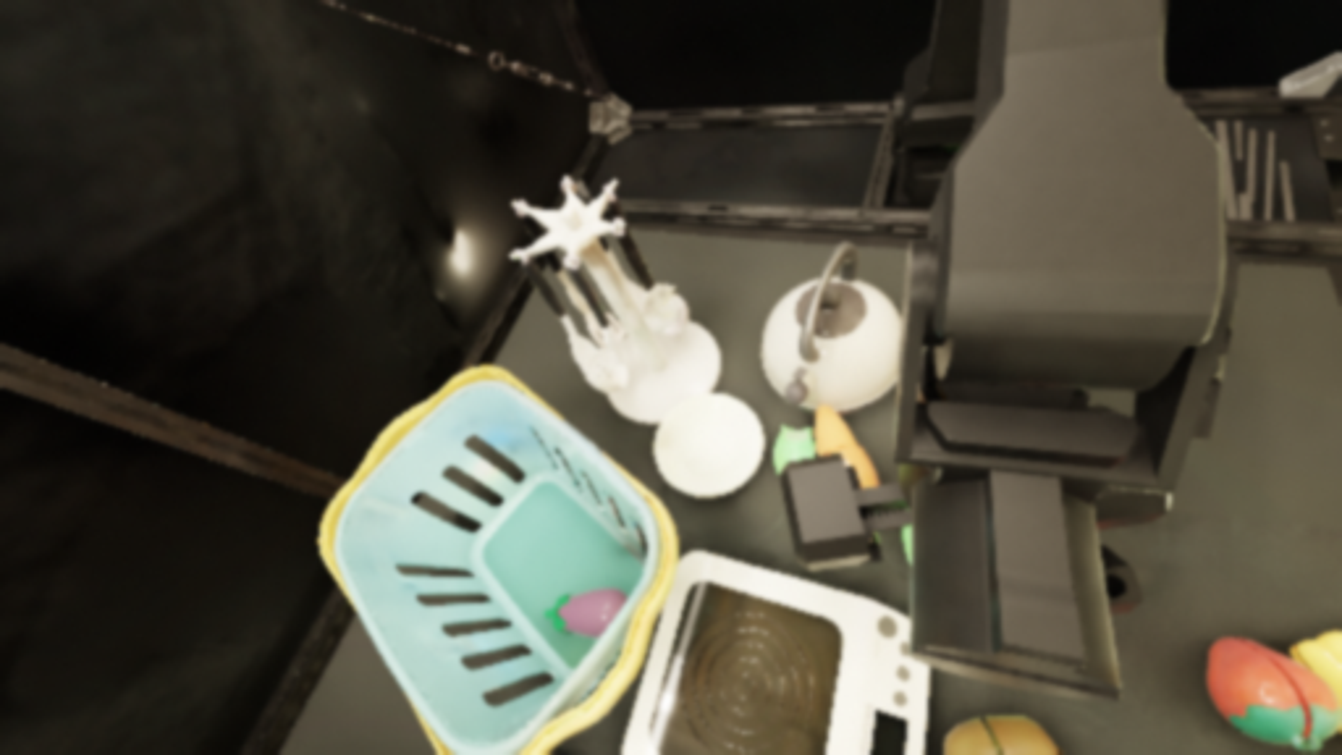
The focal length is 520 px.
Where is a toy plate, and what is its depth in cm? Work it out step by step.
Position in the image: (706, 457)
Opposite edges: (655, 444), (762, 444)
Size in the image = 762 - 655 = 107 px
Actual size ~ 9.8 cm
Depth = focal length * actual size / size in the image = 520 * 9.8 / 107 = 47.6 cm
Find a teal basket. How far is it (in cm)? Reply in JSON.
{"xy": [360, 528], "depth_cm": 40.6}
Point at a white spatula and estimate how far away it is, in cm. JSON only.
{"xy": [596, 373], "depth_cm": 49.3}
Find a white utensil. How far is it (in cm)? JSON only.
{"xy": [617, 352], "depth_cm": 43.1}
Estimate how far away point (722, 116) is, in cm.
68.7
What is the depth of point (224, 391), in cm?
39.2
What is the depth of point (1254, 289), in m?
0.417
